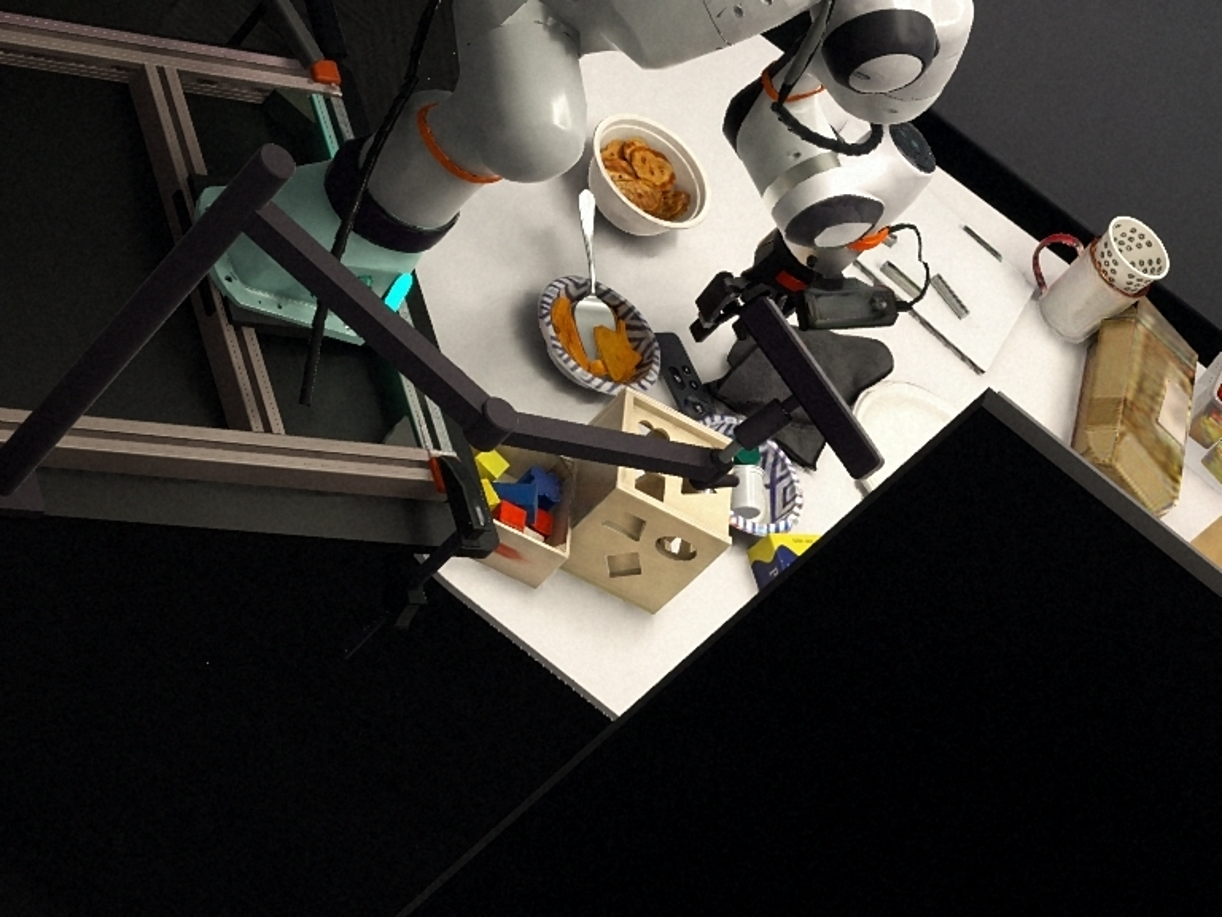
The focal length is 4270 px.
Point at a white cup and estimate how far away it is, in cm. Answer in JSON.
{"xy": [1130, 266], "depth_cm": 492.1}
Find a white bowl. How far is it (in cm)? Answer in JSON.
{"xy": [694, 169], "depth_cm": 471.4}
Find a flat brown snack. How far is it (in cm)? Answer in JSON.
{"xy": [664, 182], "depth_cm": 470.7}
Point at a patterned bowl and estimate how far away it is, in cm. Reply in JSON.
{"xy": [572, 288], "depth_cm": 452.2}
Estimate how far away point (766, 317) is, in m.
3.63
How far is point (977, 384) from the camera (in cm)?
488.4
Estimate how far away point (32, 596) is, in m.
4.94
